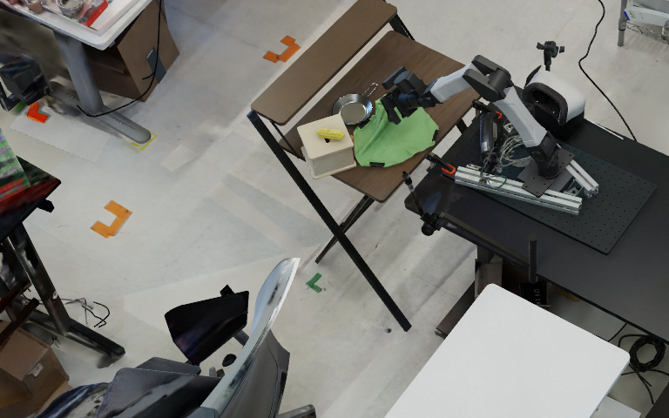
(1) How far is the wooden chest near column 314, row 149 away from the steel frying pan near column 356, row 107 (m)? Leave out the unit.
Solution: 0.31
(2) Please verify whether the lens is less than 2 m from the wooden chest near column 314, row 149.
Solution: Nope.
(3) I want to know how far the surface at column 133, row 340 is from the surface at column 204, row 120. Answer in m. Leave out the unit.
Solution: 1.08
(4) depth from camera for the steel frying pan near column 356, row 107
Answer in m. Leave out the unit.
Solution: 4.59
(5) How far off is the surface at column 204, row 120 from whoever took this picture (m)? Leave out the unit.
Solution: 5.59
